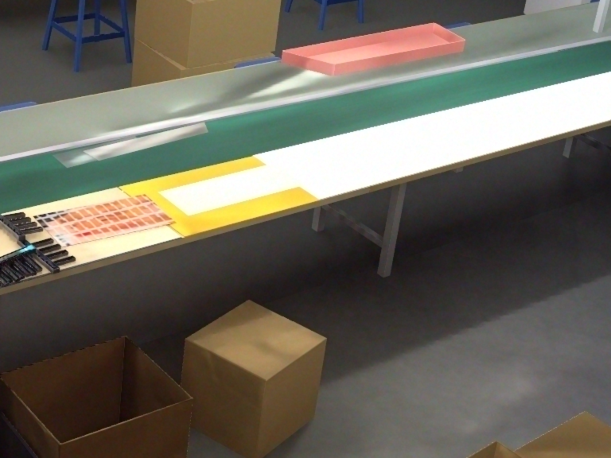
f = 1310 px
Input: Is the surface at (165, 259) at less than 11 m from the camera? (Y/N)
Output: Y
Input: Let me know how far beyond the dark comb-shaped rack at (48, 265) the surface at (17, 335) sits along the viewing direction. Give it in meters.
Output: 0.89 m
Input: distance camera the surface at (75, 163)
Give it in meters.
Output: 4.51 m
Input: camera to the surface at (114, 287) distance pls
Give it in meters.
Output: 5.12 m
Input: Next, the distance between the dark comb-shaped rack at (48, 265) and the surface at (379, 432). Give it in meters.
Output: 1.34 m
